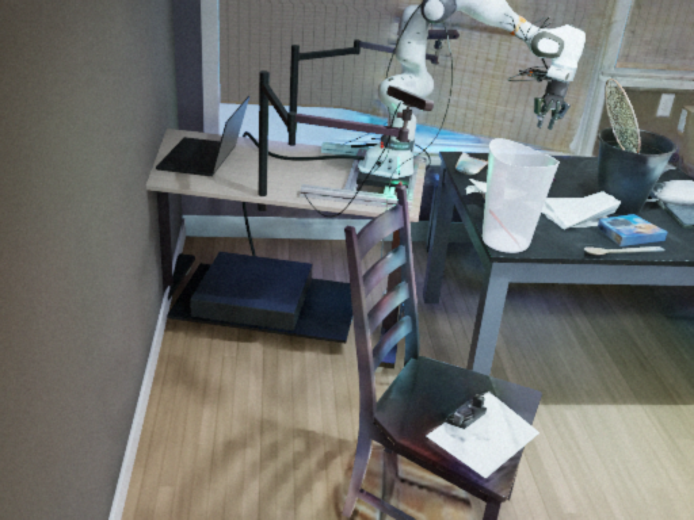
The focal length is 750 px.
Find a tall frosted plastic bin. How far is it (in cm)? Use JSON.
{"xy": [529, 179], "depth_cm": 236.8}
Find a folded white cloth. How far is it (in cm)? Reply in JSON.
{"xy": [571, 210], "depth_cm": 277.6}
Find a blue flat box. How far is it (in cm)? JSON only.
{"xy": [633, 234], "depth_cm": 263.4}
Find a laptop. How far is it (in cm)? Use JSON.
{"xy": [213, 156], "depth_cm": 306.9}
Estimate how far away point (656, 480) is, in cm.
270.3
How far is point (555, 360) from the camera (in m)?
3.292
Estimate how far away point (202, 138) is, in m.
3.275
